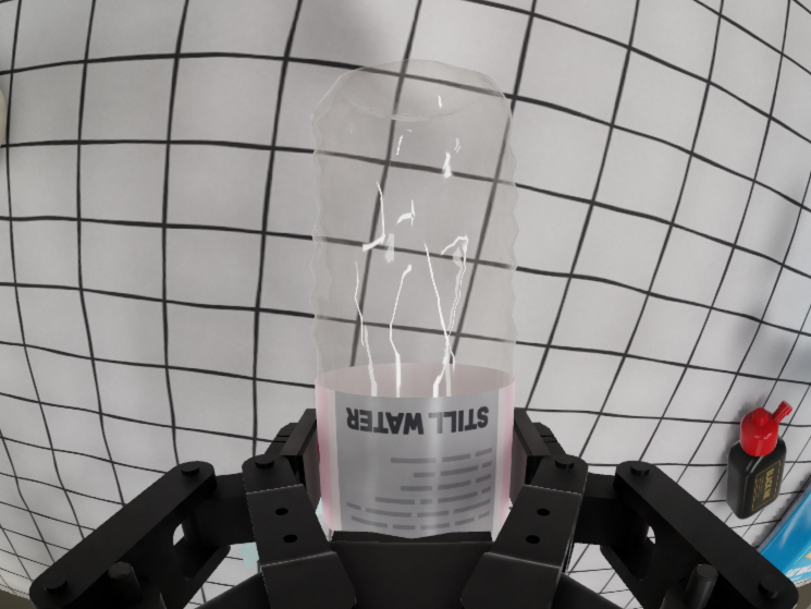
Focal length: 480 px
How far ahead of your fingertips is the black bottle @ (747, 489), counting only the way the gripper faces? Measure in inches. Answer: 4.0 inches.
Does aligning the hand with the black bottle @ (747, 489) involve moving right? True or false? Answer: True.
